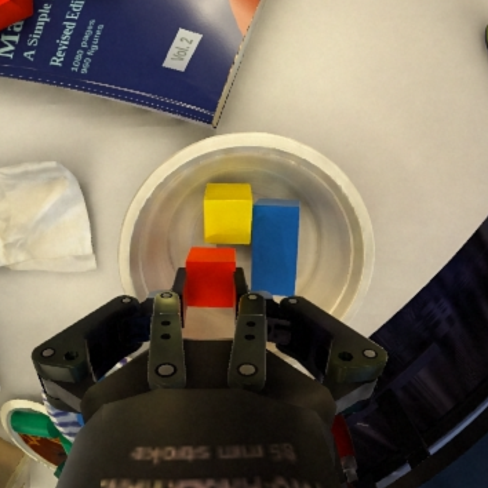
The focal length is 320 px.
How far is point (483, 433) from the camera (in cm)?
11.7
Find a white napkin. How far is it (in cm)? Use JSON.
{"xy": [32, 228], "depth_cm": 23.3}
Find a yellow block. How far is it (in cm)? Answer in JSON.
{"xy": [233, 225], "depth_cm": 19.8}
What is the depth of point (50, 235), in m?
0.237
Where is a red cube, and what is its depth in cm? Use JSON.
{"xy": [214, 283], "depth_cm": 18.6}
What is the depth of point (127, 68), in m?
0.170
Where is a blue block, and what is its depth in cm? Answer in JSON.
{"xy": [277, 230], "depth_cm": 19.7}
